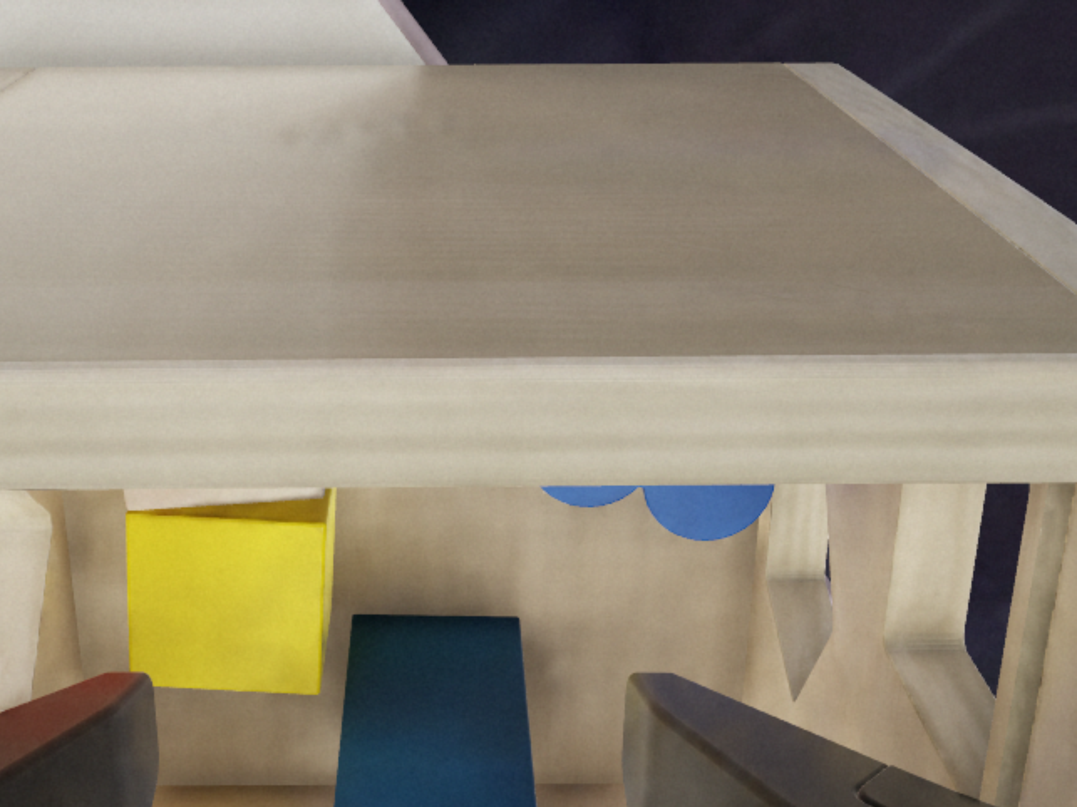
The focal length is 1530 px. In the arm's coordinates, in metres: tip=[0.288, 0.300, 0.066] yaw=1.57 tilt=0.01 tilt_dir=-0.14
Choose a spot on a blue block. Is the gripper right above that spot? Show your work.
Blue block: at (421, 685)
Spot straight below the gripper: (410, 304)
Offset right in the image ≈ 0.001 m
Offset up in the image ≈ -0.057 m
Image right, in the arm's axes = (cos(yaw), sin(yaw)) = (cos(1.57), sin(1.57)) = (0.001, 1.000)
Image up, in the arm's axes = (-sin(yaw), cos(yaw)) = (-1.000, 0.001)
Move = offset right · image right + offset up · image up = 0.001 · (0.001, 1.000) + (-0.057) · (-1.000, 0.001) = (0.057, 0.001) m
Target = tip + move = (0.288, 0.300) + (0.057, 0.001) = (0.345, 0.301) m
Distance to move = √(0.057² + 0.001²) = 0.057 m
Lined up (within 0.02 m)? 0.057 ≥ 0.02, so no
